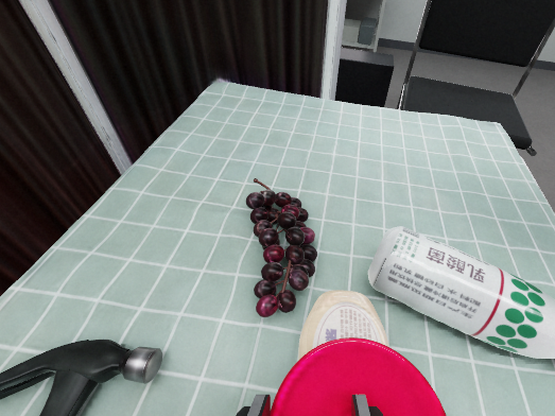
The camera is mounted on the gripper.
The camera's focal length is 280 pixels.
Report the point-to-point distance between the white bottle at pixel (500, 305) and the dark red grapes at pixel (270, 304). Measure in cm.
20
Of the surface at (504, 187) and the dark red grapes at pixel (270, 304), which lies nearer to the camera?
dark red grapes at pixel (270, 304)
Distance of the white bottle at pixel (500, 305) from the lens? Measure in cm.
20
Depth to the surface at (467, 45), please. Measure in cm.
112
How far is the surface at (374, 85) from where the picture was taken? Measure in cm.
163
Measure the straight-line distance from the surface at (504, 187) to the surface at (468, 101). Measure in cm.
95
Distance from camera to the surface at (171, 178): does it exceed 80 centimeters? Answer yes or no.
No.
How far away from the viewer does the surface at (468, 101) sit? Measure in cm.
109
